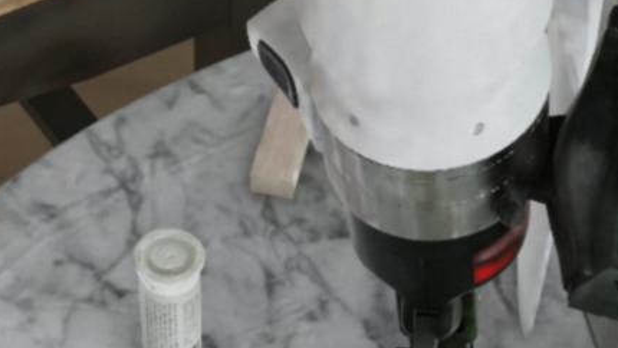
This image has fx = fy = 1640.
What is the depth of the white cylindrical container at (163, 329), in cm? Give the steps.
Real size ≈ 2.9 cm
Edges: (142, 331), (200, 328)
Apparent size = √((200 − 142)² + (331 − 328)²) = 58 px
Depth = focal length × real size / apparent size = 1640 × 2.9 / 58 = 82.0 cm
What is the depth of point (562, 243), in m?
0.62
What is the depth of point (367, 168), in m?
0.59
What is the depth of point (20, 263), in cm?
88.6
